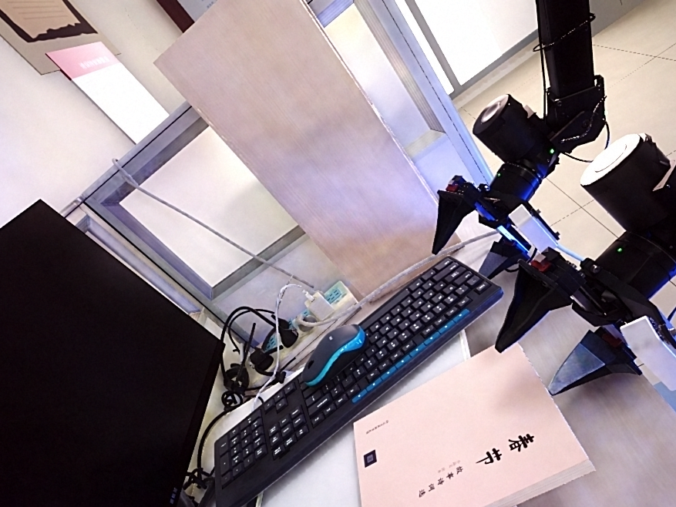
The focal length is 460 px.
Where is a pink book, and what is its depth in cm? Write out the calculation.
Pixel: (442, 471)
Opposite edges: (360, 490), (554, 403)
Size in the image = sqrt((554 - 360)^2 + (490 - 403)^2) = 213 px
Real size: about 21.0 cm
Distance from the camera = focal length * real size / size in the image = 460 * 21.0 / 213 = 45.4 cm
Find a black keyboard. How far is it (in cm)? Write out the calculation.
Pixel: (389, 350)
Opposite edges: (215, 485), (477, 272)
Size in the image = sqrt((477 - 215)^2 + (485 - 272)^2) = 338 px
Real size: about 44.1 cm
Distance from the camera = focal length * real size / size in the image = 460 * 44.1 / 338 = 60.0 cm
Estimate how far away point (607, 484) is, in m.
0.406
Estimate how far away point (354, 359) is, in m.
0.610
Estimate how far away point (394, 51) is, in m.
0.734
